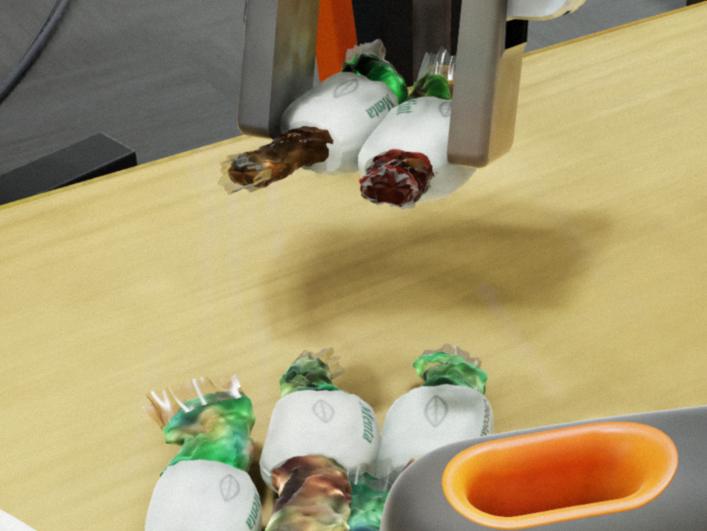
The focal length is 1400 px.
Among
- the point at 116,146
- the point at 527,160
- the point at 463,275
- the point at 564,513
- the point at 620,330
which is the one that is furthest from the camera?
the point at 116,146

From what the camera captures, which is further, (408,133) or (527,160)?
(527,160)

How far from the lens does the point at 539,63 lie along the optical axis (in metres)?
0.43

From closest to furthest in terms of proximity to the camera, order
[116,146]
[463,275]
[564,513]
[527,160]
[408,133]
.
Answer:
1. [564,513]
2. [408,133]
3. [463,275]
4. [527,160]
5. [116,146]

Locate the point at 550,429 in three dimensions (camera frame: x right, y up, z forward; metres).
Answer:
(0.032, -0.027, 0.229)

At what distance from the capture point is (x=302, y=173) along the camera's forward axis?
38.0cm

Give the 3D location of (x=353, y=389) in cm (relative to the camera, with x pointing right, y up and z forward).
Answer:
(0.0, -2.7, 30.0)

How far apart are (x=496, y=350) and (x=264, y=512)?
0.230ft

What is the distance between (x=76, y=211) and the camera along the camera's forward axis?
365mm

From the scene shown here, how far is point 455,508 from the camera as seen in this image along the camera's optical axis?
0.705ft

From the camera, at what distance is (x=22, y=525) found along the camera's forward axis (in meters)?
0.11

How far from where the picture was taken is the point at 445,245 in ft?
1.14

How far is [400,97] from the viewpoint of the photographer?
0.905 ft

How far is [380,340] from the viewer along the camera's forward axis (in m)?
0.32

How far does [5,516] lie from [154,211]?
10.04 inches

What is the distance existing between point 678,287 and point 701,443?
11.4 centimetres

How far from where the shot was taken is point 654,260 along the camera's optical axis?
339mm

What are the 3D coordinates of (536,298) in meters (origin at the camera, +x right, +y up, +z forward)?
(0.043, -0.008, 0.327)

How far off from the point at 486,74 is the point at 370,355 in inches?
3.40

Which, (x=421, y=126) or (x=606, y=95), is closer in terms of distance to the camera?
(x=421, y=126)

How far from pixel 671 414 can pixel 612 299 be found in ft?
0.32

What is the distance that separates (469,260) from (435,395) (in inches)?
2.83

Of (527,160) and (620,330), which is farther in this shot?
(527,160)
